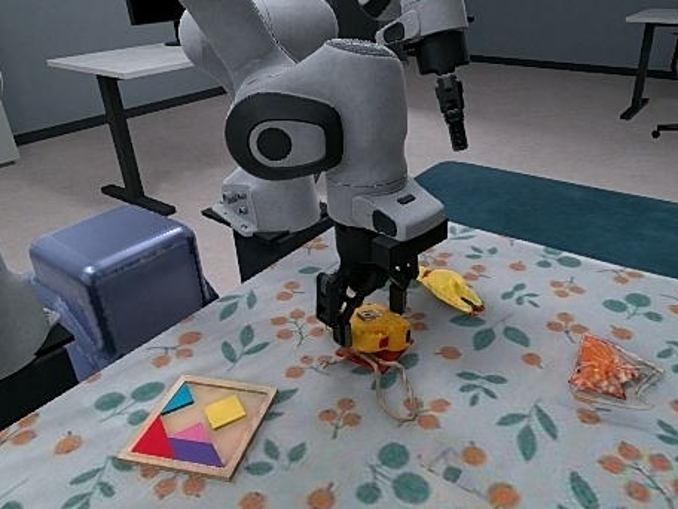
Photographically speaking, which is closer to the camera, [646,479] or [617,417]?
[646,479]

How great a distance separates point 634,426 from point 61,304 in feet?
2.814

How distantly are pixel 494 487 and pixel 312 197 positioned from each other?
24.86 inches

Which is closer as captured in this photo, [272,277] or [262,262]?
[272,277]

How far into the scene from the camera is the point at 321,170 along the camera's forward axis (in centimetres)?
52.6

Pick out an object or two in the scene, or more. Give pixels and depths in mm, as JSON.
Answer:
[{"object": "orange snack bag", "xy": [601, 368], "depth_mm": 602}, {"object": "yellow rubber chicken", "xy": [437, 280], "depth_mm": 760}, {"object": "yellow tape measure", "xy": [378, 322], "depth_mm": 662}, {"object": "wooden tangram tray", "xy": [234, 451], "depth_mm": 562}]

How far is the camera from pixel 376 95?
1.620 ft

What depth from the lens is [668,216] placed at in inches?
37.30

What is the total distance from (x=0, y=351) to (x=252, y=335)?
0.290 m

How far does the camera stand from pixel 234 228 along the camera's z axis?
3.331 feet

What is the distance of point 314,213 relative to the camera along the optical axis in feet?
3.320

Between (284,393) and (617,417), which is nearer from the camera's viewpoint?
(617,417)

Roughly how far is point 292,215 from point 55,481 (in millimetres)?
543

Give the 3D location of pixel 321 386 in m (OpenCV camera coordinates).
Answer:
(-0.018, 0.150, 0.636)

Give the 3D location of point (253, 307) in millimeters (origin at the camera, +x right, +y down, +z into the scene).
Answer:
(-119, 74, 787)

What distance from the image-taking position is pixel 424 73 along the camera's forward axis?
29.59 inches

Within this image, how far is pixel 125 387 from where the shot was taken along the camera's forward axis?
0.663 meters

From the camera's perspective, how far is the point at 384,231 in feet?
1.758
